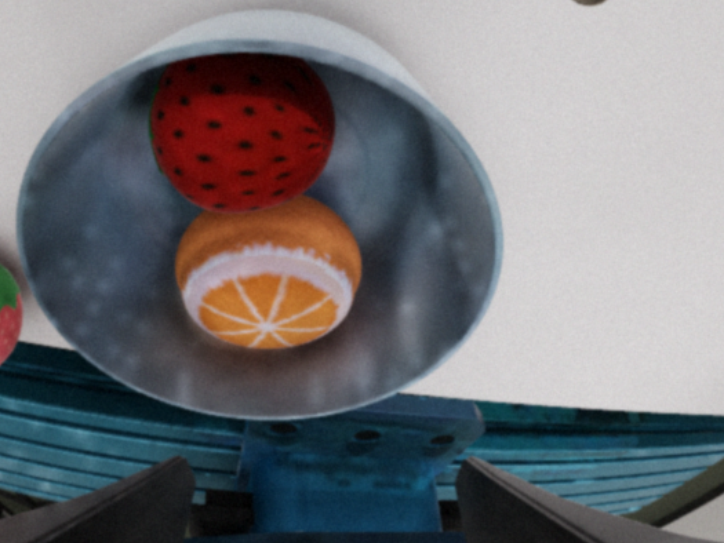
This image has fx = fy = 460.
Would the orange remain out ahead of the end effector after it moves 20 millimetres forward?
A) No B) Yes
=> B)
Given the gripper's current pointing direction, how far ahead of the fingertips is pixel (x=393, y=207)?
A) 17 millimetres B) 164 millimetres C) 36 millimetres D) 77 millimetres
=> D)
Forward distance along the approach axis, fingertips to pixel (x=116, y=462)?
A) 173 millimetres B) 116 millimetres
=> B)
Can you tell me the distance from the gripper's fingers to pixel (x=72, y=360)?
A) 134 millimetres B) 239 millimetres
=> B)
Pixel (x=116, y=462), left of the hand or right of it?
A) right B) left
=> B)
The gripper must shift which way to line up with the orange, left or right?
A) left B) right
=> A)
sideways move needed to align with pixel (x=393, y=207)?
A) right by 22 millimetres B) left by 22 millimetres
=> A)
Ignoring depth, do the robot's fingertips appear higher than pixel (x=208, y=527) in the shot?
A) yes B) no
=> A)
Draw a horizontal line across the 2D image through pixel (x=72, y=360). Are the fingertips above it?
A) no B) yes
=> A)
